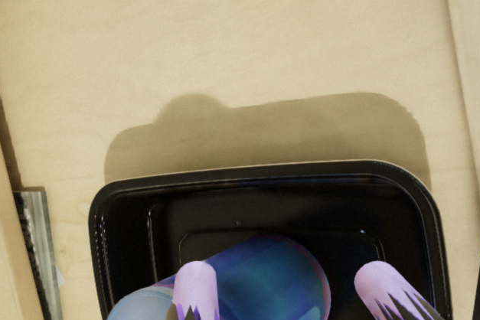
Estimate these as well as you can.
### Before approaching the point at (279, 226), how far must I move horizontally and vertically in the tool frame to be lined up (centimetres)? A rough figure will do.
It's 5 centimetres to the right and 6 centimetres down in the gripper's frame.

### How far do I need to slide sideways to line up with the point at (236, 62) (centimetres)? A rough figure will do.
Should be 2 centimetres to the right.

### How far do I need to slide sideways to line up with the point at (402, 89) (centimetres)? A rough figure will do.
Should be 10 centimetres to the right.

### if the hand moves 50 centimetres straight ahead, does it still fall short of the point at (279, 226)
no

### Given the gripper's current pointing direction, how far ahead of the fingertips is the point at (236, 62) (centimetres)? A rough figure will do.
Roughly 25 centimetres.

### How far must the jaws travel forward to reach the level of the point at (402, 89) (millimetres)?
193 millimetres along the approach axis.

